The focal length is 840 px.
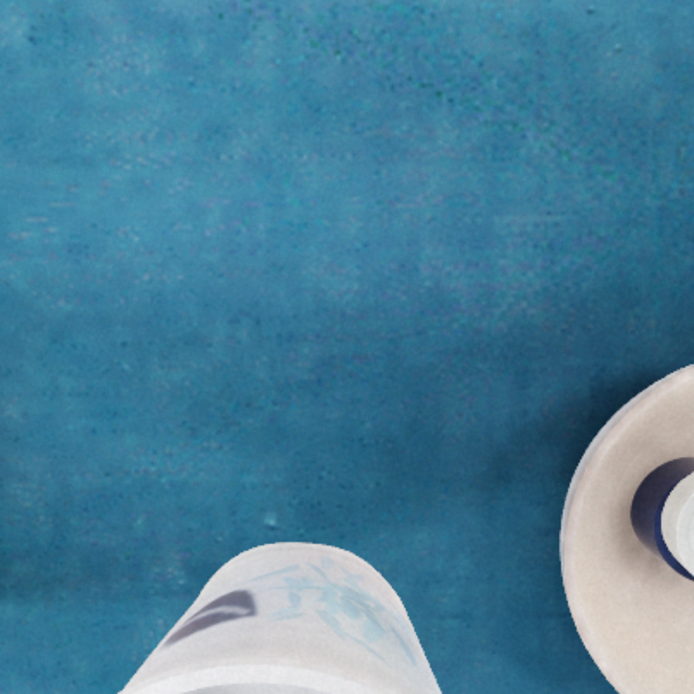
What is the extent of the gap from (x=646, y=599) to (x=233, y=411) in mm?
151

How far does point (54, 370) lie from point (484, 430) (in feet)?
0.489

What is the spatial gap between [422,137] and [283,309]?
74mm

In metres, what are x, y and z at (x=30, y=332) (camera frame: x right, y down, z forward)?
(-0.108, -0.005, 0.278)

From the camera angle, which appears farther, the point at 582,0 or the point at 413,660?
the point at 582,0

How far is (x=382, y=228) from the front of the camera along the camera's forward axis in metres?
0.285

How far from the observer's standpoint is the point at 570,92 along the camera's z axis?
0.940ft

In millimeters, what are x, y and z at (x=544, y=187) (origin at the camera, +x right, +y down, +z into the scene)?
(65, -53, 289)

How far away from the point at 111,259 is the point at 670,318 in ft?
0.624

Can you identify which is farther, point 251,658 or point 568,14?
point 568,14

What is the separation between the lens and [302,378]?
288 mm

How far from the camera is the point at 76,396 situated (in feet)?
0.924

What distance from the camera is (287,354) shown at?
0.941 ft

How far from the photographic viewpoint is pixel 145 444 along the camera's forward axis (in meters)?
0.285

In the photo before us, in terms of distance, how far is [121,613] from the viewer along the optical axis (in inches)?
11.43

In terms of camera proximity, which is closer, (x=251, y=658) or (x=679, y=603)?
(x=251, y=658)

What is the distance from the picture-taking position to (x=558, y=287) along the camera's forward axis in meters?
0.293

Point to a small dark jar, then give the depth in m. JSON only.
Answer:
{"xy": [641, 513], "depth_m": 0.283}
